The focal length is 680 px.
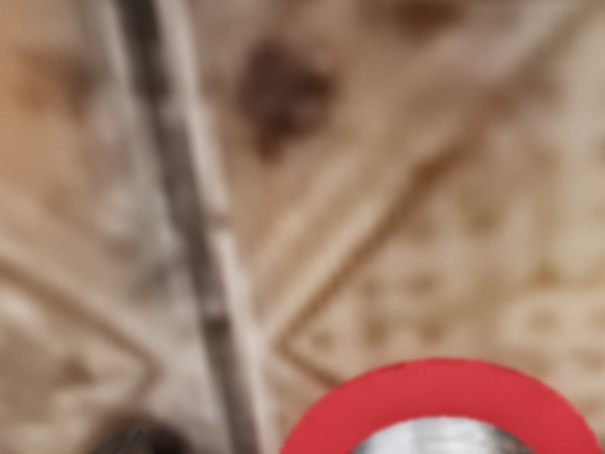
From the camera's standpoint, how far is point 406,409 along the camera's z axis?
94 millimetres

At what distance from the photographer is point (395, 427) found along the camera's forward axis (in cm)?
9.4

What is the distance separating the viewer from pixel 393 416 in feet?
0.31

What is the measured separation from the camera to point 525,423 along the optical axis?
92mm

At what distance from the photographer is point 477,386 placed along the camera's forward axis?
91mm

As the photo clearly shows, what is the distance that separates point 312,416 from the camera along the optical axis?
9.6cm

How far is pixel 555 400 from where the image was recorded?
9.0 cm
